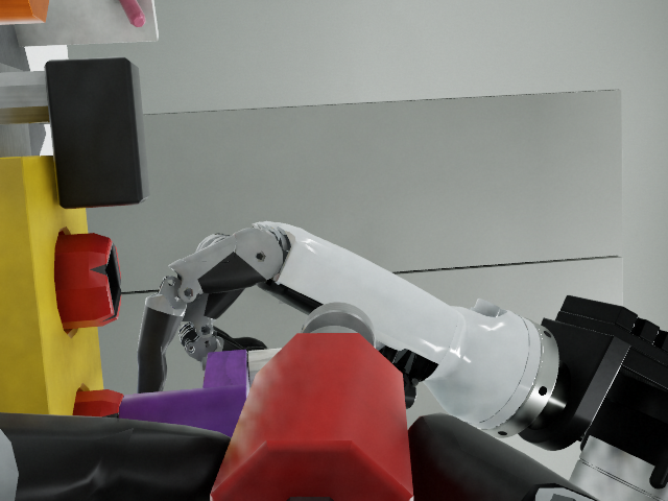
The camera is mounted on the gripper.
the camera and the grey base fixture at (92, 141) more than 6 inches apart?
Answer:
yes
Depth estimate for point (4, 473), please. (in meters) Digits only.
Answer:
0.073
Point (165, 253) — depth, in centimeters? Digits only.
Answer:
200.9
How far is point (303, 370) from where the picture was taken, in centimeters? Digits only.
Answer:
10.2
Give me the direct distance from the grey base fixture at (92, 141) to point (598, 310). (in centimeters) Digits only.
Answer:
26.1
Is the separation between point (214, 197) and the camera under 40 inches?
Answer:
no
